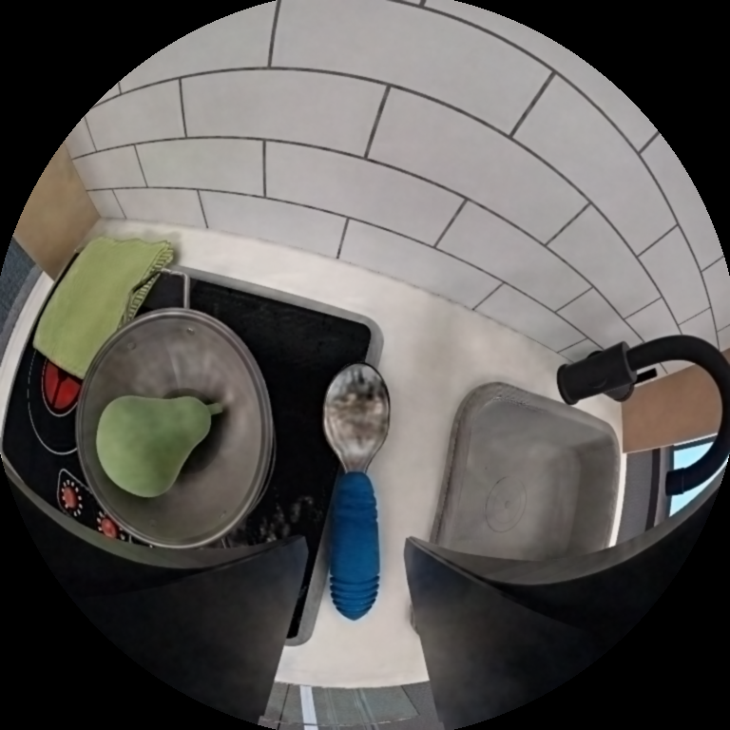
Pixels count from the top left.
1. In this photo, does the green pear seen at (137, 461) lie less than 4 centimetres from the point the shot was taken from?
No
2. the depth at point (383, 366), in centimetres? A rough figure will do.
14 centimetres
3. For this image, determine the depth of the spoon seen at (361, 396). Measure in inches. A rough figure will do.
5 inches
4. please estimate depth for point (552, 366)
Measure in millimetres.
174 millimetres
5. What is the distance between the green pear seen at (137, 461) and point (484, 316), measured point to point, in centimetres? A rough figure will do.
20 centimetres
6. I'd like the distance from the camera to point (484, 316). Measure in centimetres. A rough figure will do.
17 centimetres
